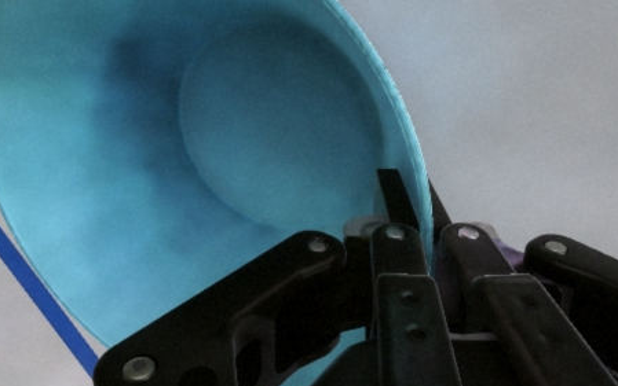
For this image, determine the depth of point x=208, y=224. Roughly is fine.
24 cm
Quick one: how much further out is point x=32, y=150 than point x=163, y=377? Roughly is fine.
13 cm
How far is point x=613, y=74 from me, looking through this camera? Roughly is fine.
16 cm
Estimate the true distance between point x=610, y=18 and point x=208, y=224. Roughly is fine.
18 cm
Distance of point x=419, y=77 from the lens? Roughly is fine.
18 cm
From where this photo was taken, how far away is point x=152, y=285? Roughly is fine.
23 cm
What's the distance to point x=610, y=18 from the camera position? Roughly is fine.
15 cm
